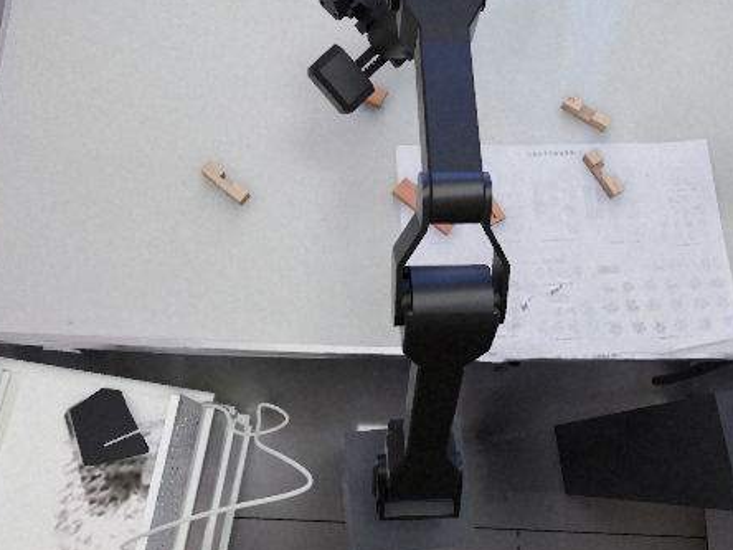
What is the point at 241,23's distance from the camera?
3.298 feet

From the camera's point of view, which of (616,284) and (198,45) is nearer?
(616,284)

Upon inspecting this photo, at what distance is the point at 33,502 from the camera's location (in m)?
1.047

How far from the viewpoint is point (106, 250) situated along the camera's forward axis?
91.4 cm

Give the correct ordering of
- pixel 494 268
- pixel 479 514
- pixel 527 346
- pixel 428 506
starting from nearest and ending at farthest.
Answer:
pixel 494 268, pixel 428 506, pixel 527 346, pixel 479 514

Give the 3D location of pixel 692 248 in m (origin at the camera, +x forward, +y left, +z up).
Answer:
(0.947, -0.424, 0.034)

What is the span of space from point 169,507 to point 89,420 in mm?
201

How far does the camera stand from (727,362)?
128.4 centimetres

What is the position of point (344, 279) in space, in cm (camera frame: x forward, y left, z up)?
(91.8, 2.8, -0.6)

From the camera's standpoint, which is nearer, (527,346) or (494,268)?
(494,268)

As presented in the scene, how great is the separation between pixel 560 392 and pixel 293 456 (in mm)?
589

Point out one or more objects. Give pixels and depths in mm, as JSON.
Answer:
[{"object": "light wooden burr block", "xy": [598, 119], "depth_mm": 971}, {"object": "black box", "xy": [86, 417], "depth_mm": 1069}, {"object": "white perforated rack", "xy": [33, 524], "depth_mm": 1040}]

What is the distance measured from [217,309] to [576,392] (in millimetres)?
963

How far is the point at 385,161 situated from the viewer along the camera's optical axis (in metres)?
0.962

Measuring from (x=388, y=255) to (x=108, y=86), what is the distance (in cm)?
43.8

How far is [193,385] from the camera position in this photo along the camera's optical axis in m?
1.562

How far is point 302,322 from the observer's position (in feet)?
2.958

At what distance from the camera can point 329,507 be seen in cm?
150.6
